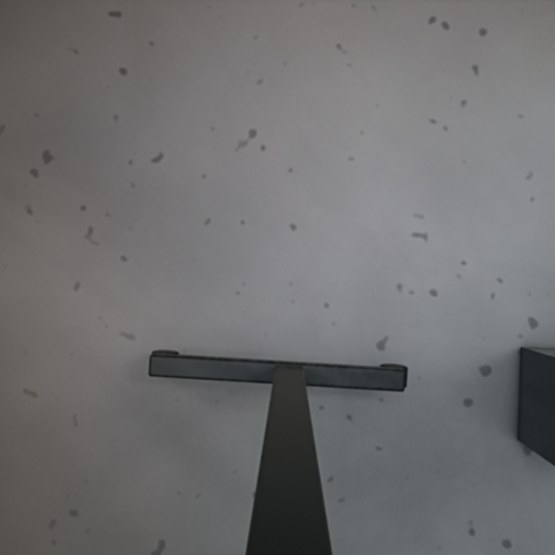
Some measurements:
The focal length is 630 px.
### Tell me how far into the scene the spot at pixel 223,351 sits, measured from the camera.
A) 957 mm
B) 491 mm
A)

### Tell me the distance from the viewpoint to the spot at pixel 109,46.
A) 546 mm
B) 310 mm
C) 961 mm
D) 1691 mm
C)

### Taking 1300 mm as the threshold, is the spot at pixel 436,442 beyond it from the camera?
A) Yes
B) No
B)

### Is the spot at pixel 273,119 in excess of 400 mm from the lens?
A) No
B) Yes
B)

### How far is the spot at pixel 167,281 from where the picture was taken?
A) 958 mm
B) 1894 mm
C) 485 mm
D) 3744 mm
A)

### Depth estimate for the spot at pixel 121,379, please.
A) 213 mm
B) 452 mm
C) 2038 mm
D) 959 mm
D)

